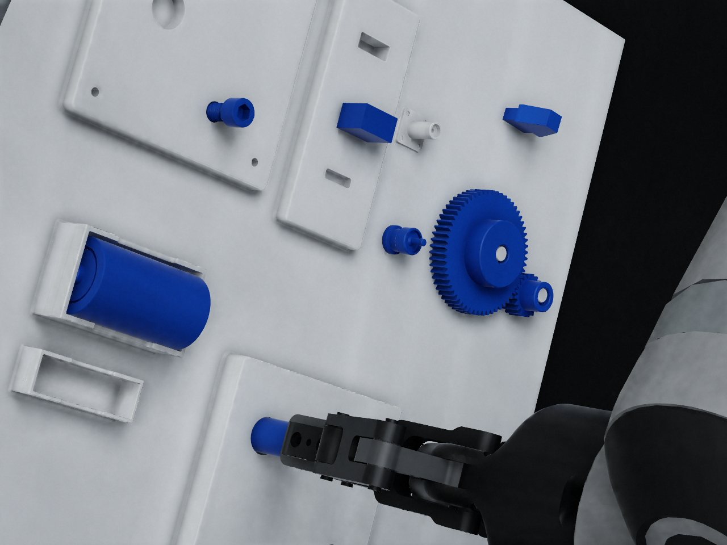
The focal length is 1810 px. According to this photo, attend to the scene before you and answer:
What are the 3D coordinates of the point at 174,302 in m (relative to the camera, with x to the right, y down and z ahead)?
(-0.077, 0.012, 0.740)

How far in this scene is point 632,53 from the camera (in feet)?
3.282

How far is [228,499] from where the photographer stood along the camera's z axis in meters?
0.794

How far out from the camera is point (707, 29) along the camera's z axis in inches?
41.24

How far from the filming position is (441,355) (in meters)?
0.902

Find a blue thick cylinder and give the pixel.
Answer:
(150, 306)

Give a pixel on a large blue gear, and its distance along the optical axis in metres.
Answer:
(473,272), 0.893 metres

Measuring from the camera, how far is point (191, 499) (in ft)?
2.599

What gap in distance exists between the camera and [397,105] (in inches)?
33.67

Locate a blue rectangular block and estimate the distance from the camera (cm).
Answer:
(362, 118), 81.8 cm

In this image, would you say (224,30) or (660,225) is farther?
(660,225)

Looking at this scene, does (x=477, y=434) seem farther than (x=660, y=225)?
No

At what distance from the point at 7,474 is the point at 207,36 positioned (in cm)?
20.2

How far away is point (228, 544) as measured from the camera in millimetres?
796

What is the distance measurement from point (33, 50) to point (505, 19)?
0.932 ft

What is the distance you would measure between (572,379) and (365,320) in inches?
6.71

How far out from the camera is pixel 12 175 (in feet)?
2.359

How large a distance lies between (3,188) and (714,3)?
49.5 centimetres

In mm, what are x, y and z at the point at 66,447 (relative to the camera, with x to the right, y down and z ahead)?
(-123, 72, 748)

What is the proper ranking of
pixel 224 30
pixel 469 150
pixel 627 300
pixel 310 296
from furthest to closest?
pixel 627 300 → pixel 469 150 → pixel 310 296 → pixel 224 30

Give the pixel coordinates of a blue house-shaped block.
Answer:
(550,120)

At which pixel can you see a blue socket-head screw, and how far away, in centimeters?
(231, 117), 76.1 centimeters
